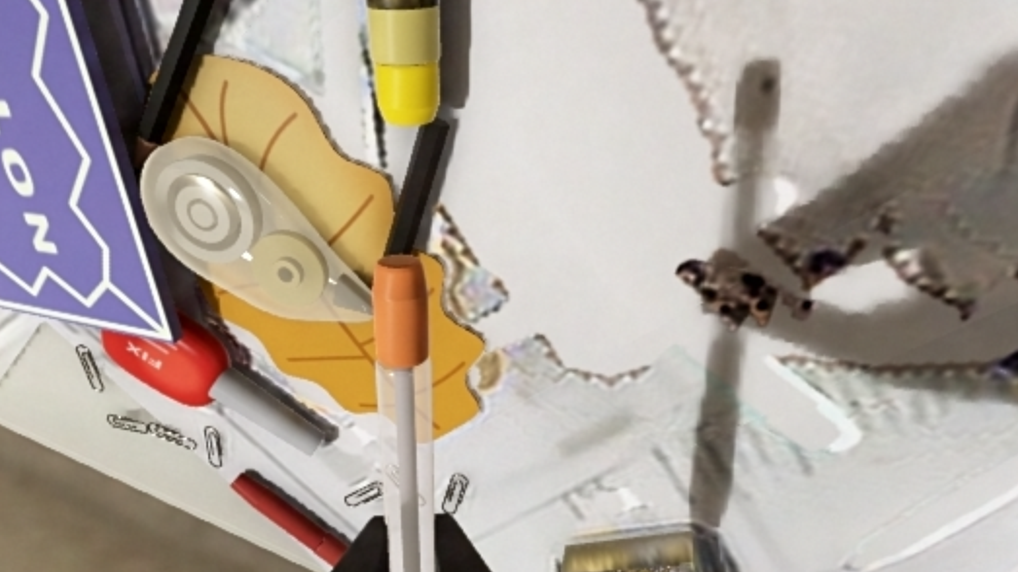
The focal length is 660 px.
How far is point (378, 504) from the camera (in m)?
0.27
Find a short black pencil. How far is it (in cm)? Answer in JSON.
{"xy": [417, 183], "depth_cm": 18.4}
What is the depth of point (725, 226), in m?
0.18
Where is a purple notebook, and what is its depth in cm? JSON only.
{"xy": [12, 55], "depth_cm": 18.7}
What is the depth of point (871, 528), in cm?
21.6
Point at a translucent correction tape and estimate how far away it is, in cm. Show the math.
Pixel: (207, 216)
Endpoints: (154, 149), (325, 320)
Apparent size = √((325 − 154)² + (320 − 149)²) = 242 px
Real size ≈ 7.0 cm
Depth = focal length × real size ÷ apparent size = 660 × 7.0 ÷ 242 = 19.1 cm
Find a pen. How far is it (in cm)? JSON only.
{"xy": [399, 417], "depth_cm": 9.6}
